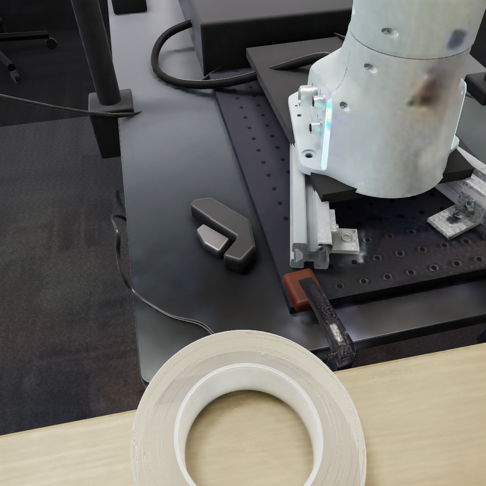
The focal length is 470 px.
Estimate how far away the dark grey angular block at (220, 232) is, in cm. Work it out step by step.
True size ≈ 5.5 cm
Edge pixels: (206, 249), (238, 213)
Size in the image = √((238 − 206)² + (249 − 213)²) = 48 px
Depth = focal length × true size / size in the image = 470 × 5.5 / 48 = 53.9 cm
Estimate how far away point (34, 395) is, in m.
1.17
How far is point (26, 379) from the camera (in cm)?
120.3
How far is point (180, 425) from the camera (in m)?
0.26
